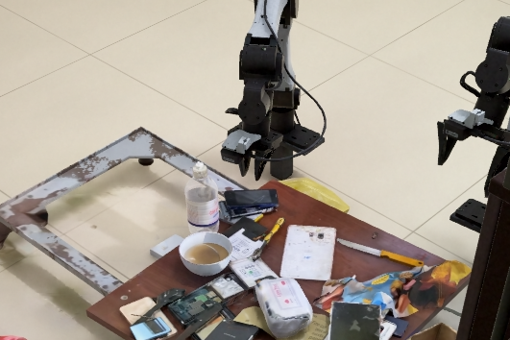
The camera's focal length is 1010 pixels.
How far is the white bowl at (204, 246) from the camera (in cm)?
207.8
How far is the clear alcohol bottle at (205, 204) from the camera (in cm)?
215.0
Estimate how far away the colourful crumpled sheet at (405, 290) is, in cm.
211.8
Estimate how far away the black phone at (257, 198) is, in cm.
224.9
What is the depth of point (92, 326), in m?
2.183
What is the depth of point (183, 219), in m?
2.458
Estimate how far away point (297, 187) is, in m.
2.410
